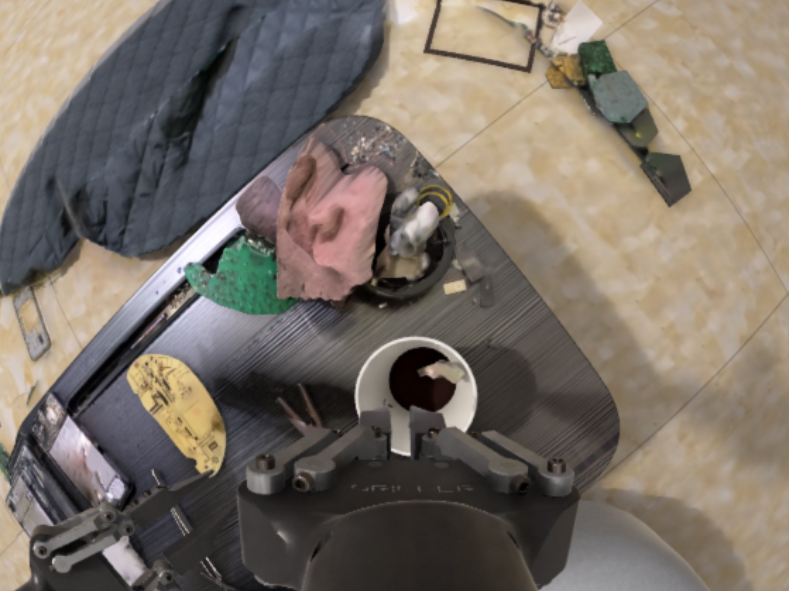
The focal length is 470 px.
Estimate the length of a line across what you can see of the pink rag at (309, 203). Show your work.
True span ≈ 13.4 cm
Edges: (294, 297), (320, 141)
Span in the image = √((320 − 294)² + (297 − 141)²) = 158 px
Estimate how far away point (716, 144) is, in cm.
55.9
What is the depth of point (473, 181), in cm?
63.0
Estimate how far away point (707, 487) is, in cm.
55.1
